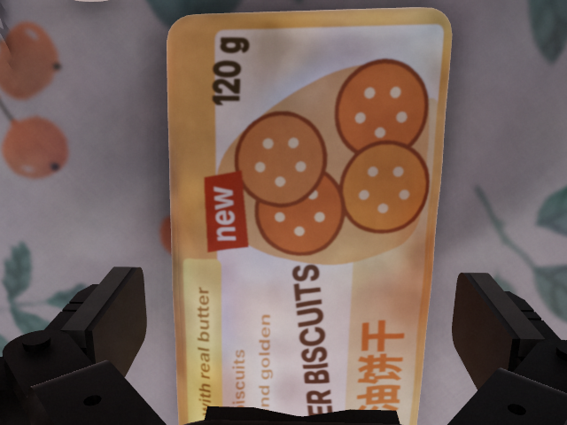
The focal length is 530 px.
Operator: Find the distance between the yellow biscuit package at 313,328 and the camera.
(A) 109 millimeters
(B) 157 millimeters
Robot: B
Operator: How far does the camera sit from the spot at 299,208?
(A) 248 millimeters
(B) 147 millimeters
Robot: B
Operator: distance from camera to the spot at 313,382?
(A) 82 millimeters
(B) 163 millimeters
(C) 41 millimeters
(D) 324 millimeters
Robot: B
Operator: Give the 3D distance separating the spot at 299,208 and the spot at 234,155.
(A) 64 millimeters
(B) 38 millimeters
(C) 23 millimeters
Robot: C
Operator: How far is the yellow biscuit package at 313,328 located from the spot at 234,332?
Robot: 23 millimeters.
